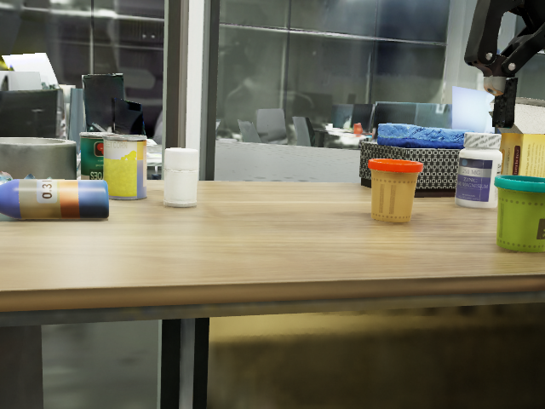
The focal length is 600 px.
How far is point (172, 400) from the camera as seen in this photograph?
86.0 centimetres

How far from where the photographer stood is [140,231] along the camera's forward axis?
0.48 meters

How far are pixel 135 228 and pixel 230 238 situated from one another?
0.264ft

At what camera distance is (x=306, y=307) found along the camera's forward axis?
0.39m

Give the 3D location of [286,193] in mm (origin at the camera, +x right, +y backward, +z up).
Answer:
(17, -720, 13)

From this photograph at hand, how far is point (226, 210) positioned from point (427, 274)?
0.25 m

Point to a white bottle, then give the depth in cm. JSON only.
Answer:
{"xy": [482, 189], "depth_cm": 66.2}

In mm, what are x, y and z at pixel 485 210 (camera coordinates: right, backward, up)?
(237, -670, -6)

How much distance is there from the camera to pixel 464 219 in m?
0.60

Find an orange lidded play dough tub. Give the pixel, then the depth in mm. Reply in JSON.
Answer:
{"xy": [389, 196], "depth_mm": 560}

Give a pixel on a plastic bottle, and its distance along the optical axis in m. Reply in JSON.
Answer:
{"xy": [15, 193], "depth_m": 0.490}

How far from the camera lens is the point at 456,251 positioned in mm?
464

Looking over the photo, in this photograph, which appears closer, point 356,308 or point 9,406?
point 356,308

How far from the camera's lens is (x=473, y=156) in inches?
26.02

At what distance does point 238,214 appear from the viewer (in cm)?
57.5

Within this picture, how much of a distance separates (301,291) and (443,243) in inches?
6.85

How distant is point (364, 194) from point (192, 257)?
0.38m

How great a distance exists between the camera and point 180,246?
1.442ft

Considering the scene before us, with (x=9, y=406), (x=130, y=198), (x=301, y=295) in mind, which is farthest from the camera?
(x=130, y=198)

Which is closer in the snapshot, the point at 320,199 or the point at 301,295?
the point at 301,295
